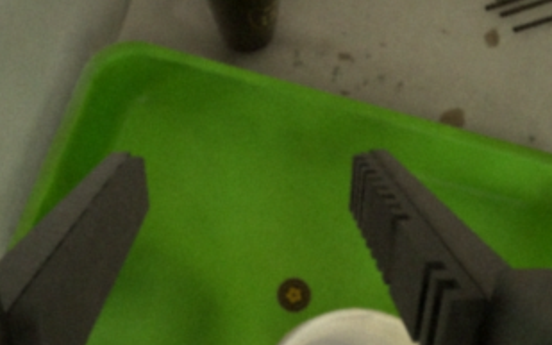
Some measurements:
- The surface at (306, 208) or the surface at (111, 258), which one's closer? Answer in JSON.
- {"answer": "surface at (111, 258)"}
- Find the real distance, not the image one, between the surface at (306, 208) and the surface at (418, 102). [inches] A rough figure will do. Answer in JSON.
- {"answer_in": 5}
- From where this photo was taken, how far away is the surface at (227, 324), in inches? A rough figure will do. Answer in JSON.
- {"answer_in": 13}
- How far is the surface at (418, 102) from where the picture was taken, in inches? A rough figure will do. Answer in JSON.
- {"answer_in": 15}
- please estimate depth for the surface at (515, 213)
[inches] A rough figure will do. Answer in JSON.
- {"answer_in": 14}
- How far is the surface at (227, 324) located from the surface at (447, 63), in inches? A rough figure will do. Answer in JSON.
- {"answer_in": 11}
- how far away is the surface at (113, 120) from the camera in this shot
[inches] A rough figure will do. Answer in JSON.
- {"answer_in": 15}
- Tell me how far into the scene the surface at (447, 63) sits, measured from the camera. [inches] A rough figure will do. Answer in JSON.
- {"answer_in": 16}
